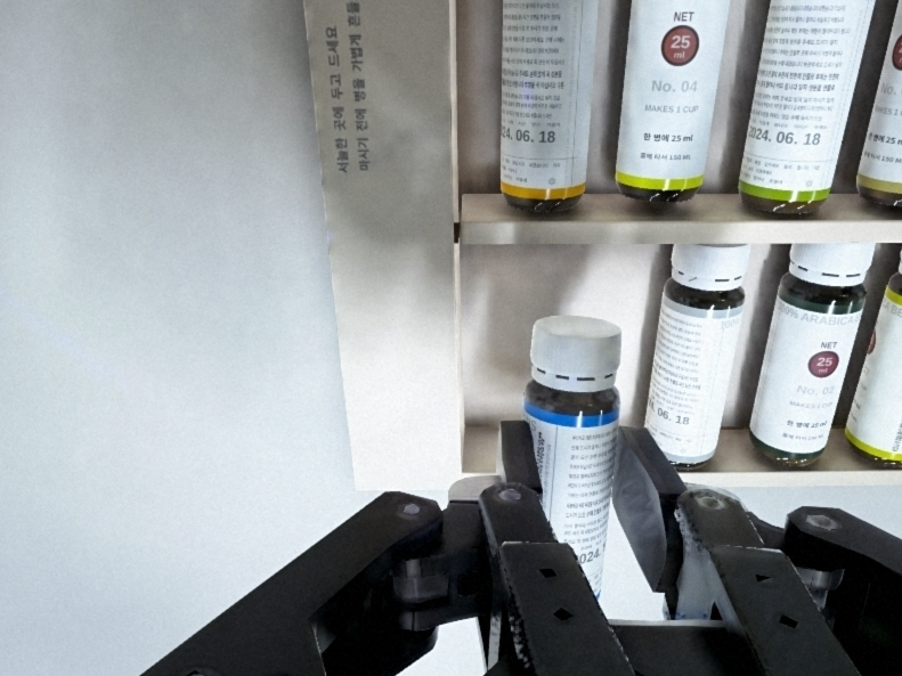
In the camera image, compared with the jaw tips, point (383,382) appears higher.
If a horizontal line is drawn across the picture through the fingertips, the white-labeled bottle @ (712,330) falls above it.
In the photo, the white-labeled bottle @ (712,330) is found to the right of the gripper.
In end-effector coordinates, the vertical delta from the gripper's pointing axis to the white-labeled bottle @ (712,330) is 2.5 centimeters up.
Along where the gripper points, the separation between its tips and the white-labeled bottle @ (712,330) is 3.5 centimeters.
